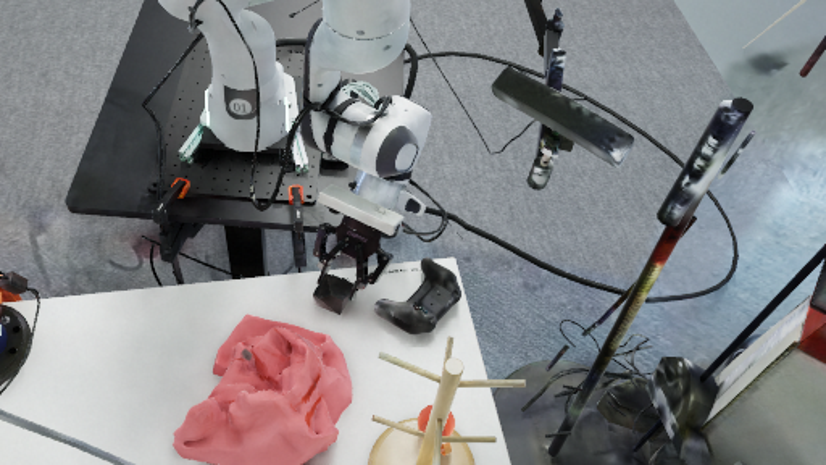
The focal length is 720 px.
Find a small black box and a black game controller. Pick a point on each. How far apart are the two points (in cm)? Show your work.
Small black box: pixel (334, 293), depth ≈ 122.7 cm
Black game controller: pixel (423, 314), depth ≈ 122.3 cm
Offset in the image plane ≈ 15.6 cm
Depth offset = 122.7 − 122.3 = 0.4 cm
Distance = √(offset in the image plane² + depth offset²) = √(15.6² + 0.4²) = 15.6 cm
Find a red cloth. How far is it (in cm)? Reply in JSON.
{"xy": [266, 364], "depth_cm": 109.8}
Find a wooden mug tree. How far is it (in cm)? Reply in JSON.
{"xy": [397, 449], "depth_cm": 110.9}
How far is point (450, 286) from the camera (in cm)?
125.9
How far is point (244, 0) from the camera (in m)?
1.10
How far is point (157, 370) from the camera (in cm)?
116.1
